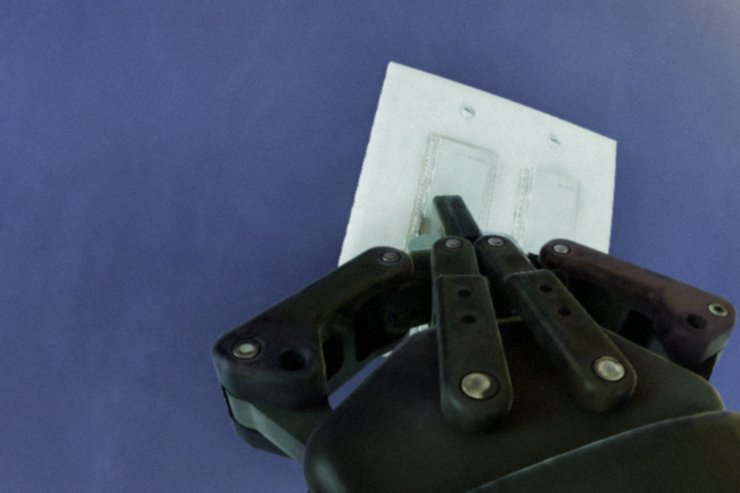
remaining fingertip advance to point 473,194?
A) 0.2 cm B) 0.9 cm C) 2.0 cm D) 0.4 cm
C)
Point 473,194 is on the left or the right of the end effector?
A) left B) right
B)
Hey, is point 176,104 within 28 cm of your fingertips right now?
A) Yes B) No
A)
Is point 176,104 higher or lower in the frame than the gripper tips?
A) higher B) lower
A)
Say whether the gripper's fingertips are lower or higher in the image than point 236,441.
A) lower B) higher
B)
